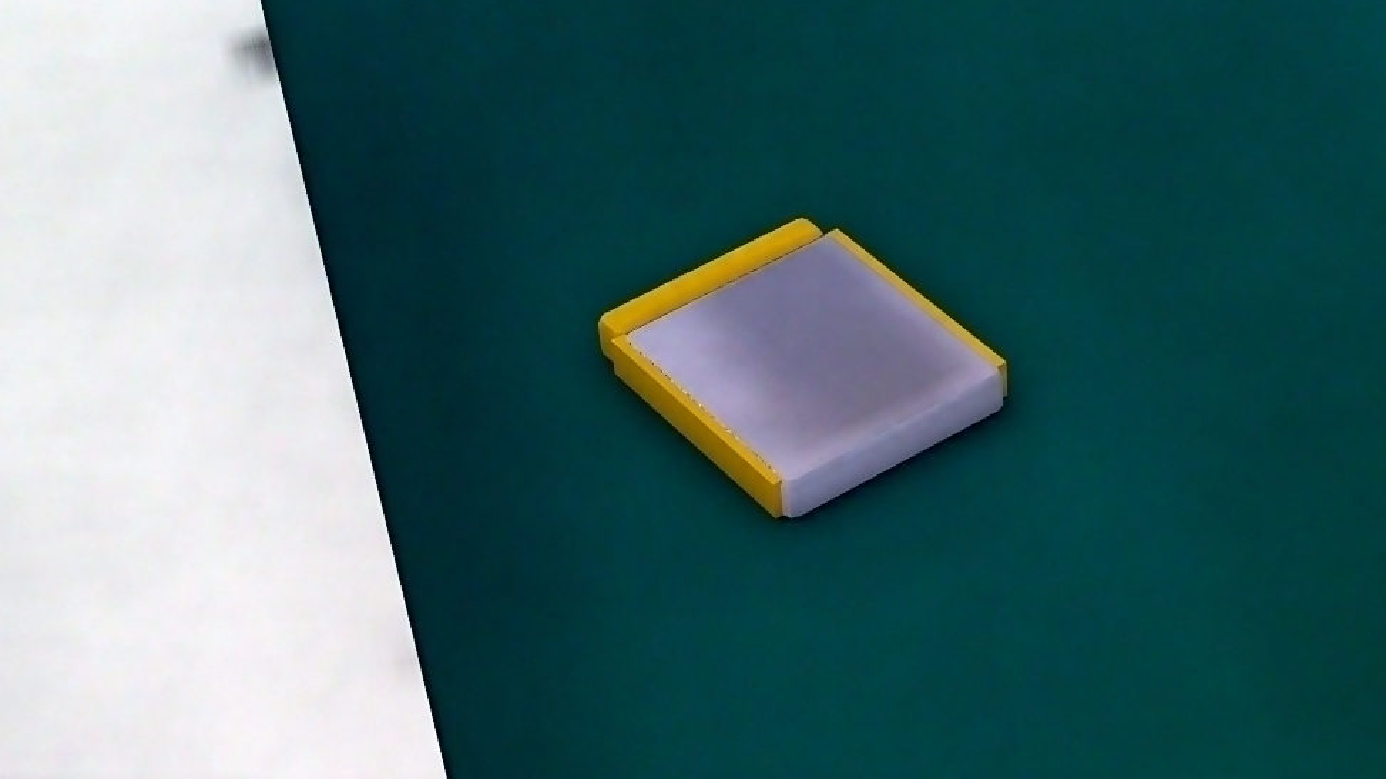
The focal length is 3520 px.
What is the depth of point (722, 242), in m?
0.309
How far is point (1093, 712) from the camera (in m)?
0.261
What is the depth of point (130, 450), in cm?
28.9
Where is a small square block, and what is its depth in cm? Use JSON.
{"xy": [722, 341], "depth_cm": 29.1}
